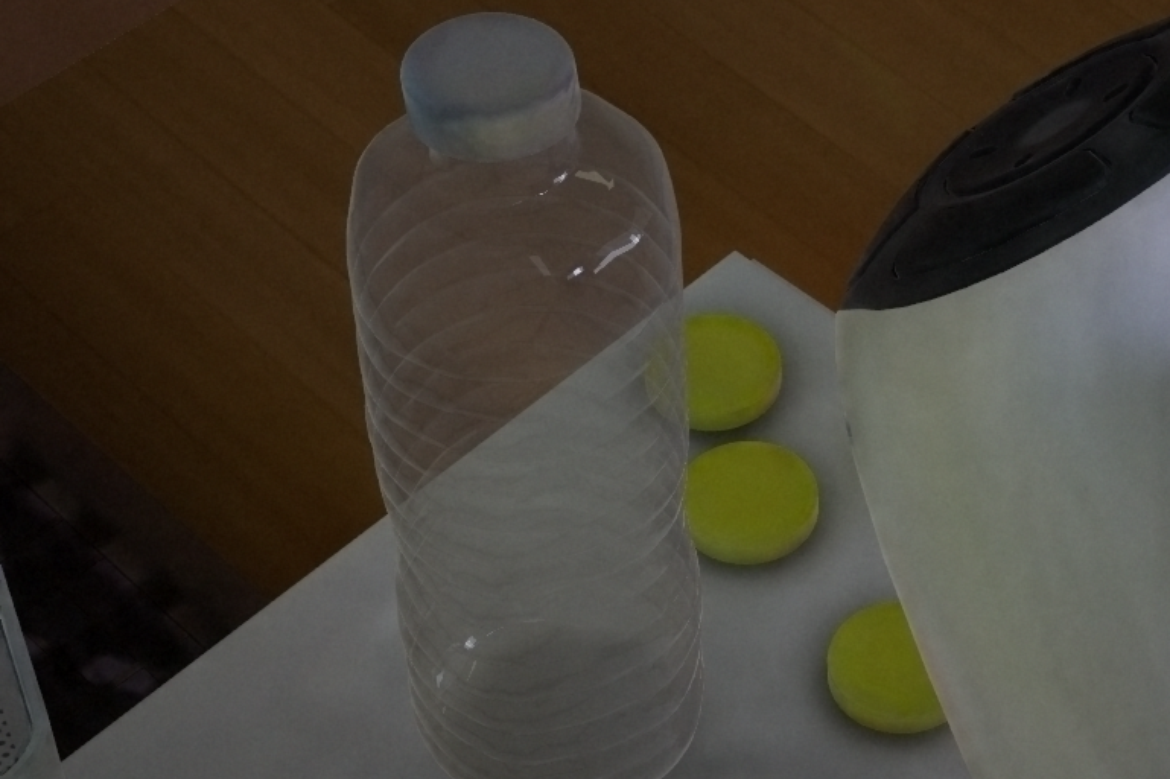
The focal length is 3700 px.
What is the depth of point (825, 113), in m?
1.83
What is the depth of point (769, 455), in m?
0.85
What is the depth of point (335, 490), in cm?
167.5
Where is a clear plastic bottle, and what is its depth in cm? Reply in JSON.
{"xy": [583, 694], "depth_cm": 75.6}
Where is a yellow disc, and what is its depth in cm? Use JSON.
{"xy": [728, 522], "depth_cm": 84.1}
